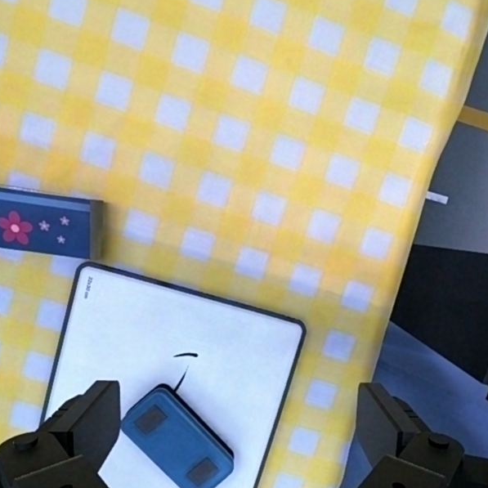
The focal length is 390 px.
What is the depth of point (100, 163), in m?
0.363
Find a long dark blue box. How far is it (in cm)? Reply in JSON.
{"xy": [18, 212], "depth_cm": 32.9}
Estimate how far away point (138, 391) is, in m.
0.391
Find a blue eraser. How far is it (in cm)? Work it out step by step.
Position in the image: (208, 456)
Endpoints: (138, 401), (220, 482)
Size in pixels = sqrt((220 - 138)^2 + (482 - 401)^2) = 115 px
Actual size ≈ 11.5 cm
Distance from the camera = focal length * actual size / size in pixels = 390 * 11.5 / 115 = 39.0 cm
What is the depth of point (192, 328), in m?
0.385
